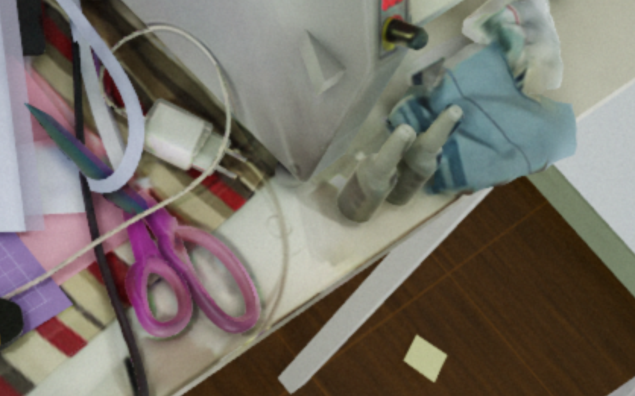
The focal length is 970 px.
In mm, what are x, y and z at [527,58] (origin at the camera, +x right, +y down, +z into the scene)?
(190, -126, 881)

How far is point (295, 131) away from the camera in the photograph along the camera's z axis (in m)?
0.670

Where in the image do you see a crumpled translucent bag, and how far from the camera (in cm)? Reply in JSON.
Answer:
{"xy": [511, 28], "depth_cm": 88.9}

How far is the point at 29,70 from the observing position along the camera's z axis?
2.351 feet

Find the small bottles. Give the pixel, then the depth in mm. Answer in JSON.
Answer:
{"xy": [356, 196], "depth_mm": 738}

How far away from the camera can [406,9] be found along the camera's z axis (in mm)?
611

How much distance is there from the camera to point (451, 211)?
4.466ft

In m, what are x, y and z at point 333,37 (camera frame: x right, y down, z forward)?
(0.010, -0.100, 0.605)

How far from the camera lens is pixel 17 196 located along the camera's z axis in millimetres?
644

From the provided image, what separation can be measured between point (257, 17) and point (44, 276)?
21.7cm

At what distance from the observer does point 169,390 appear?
622 millimetres

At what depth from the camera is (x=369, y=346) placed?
1.981 meters

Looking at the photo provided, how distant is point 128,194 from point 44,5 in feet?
0.615

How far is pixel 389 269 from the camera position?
1.503 meters

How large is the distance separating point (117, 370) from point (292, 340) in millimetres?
1315

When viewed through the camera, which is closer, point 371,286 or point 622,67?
point 622,67

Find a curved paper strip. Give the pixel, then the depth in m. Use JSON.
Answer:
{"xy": [111, 62], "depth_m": 0.700}

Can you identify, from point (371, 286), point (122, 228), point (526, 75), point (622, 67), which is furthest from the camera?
point (371, 286)

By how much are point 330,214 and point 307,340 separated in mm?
1209

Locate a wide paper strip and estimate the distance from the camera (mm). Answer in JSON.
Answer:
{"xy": [0, 15], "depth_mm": 702}
